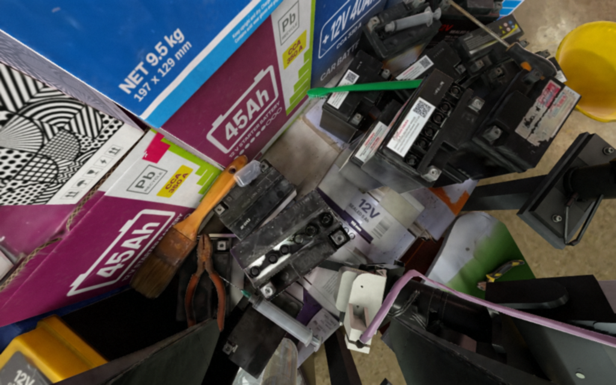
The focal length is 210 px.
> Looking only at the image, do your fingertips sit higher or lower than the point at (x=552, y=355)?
Higher.
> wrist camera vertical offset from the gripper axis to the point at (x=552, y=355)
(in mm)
down 92
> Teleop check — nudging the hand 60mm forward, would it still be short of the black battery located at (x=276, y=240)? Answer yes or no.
Yes.
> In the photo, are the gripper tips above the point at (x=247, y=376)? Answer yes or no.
Yes.
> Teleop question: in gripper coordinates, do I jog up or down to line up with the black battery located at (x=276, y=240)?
down
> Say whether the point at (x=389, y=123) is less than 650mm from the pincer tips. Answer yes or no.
Yes.
